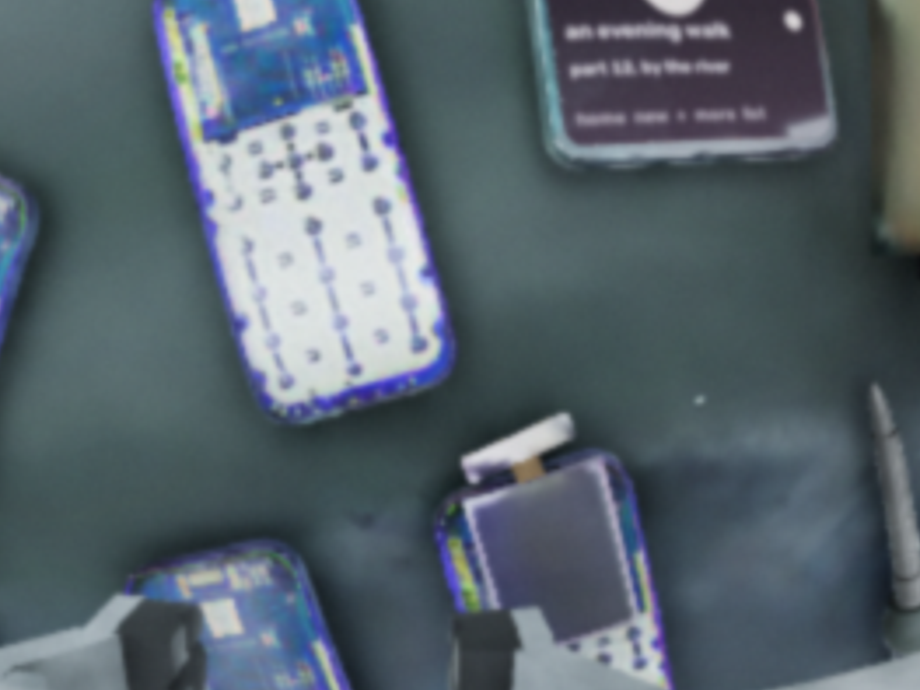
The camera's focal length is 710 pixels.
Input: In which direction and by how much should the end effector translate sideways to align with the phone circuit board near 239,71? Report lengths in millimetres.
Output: 25 millimeters to the left.
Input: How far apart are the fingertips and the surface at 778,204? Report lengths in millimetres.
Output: Approx. 150 millimeters.
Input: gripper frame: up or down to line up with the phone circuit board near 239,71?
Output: Up.
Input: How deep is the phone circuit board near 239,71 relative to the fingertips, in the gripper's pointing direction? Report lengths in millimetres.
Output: Approx. 48 millimeters.
